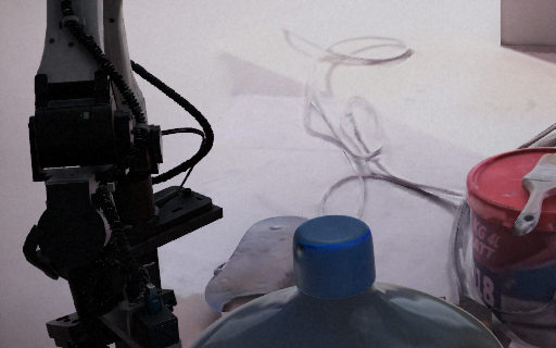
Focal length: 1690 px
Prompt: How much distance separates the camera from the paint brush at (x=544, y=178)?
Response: The depth is 1.95 m.

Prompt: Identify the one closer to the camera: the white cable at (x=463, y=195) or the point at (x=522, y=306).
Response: The point at (x=522, y=306).

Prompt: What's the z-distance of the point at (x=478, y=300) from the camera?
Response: It's about 1.98 m away.

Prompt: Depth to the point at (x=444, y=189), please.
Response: I'd estimate 2.35 m.

